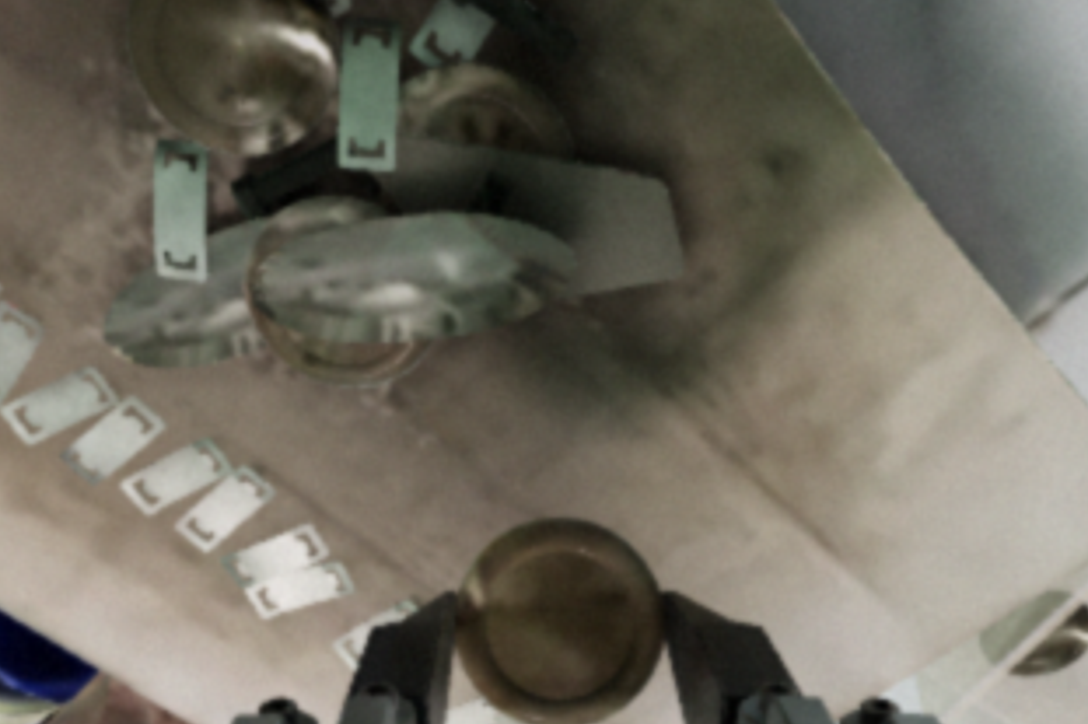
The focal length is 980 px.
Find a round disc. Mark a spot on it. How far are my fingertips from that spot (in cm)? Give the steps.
Where the fingertips would meet: at (558, 605), depth ≈ 20.0 cm
Round disc: at (544, 589), depth ≈ 19.3 cm
Ahead = object depth - fingertip depth = 19.3 - 20.0 = -0.7 cm
Right of the fingertips ≈ -0.3 cm
Down from the fingertips ≈ -0.4 cm
Straight-line distance = sqrt(ahead^2 + right^2 + down^2) = sqrt((-0.7)^2 + (-0.3)^2 + (-0.4)^2) = 0.9 cm
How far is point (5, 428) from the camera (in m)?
0.243
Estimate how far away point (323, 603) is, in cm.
27.0
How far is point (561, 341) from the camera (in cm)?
22.8
